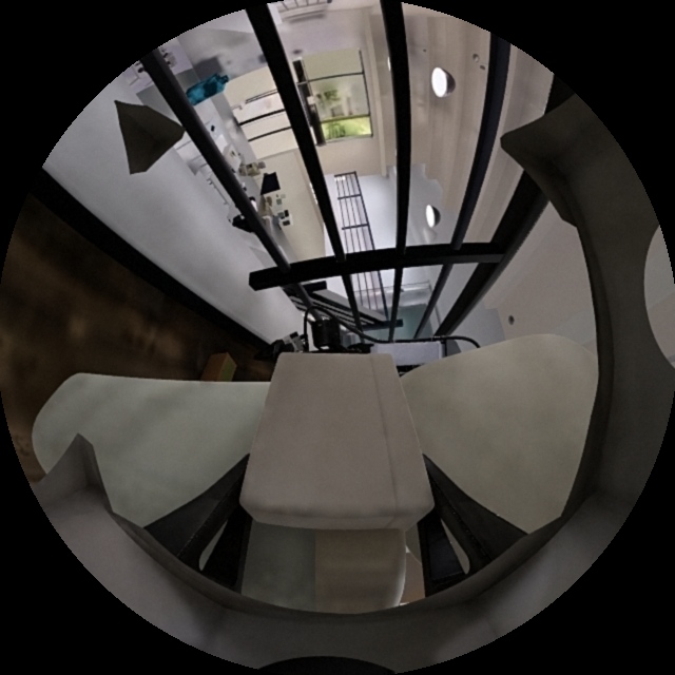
How far is the spot at pixel column 535, row 385 away from the spot at pixel column 191, row 473 in cm? 24.6 centimetres
What is the distance between the camera and the spot at pixel column 210, row 469 in cm? 10.1 centimetres
Tell me which of the spot at pixel column 535, row 385 and the spot at pixel column 347, row 455 sits nearer to the lens. the spot at pixel column 347, row 455
Depth estimate for the spot at pixel column 311, row 448, please. Use cm. 8.3 centimetres
What distance separates the spot at pixel column 355, row 420 from the camera in cm? 9.6 centimetres
Estimate the distance between the camera and the spot at pixel column 95, row 247. Use cm. 26.0 centimetres
